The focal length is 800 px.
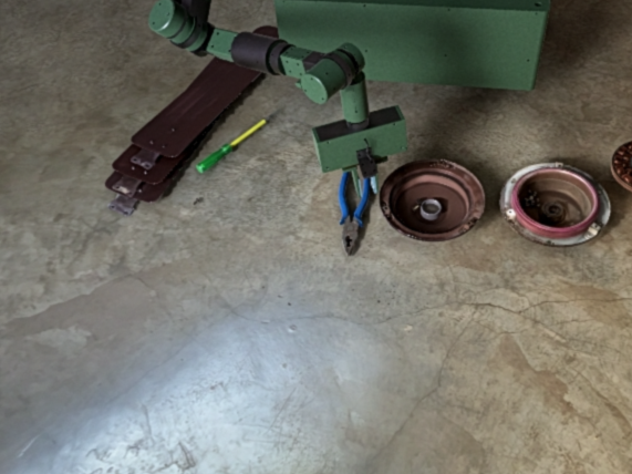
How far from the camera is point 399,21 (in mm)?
1499

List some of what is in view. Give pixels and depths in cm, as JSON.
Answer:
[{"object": "blue handled pliers", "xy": [352, 237], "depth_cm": 146.2}, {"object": "fan blade", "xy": [190, 111], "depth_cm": 168.1}, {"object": "green handled screwdriver", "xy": [213, 161], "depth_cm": 160.1}, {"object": "motor cover", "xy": [551, 187], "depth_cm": 150.5}]

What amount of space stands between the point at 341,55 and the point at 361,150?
0.198 metres

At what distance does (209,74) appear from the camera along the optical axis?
176.0cm

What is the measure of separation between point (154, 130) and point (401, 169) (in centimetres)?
52.5

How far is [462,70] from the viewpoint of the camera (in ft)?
5.138

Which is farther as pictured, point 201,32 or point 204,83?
point 204,83

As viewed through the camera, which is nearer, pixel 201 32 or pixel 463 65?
pixel 201 32

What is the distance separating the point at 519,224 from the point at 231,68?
2.419 feet

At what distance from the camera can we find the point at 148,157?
1603 mm

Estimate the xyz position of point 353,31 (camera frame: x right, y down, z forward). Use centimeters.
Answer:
(7.3, -39.7, 153.7)

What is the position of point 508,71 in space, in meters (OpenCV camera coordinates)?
(0.373, -0.321, 1.548)

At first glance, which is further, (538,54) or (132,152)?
(132,152)

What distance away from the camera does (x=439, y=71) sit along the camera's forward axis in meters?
1.578

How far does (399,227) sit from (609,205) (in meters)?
0.379

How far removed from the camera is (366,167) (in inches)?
53.81

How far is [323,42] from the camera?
1.572 metres

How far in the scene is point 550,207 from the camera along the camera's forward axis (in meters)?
1.473
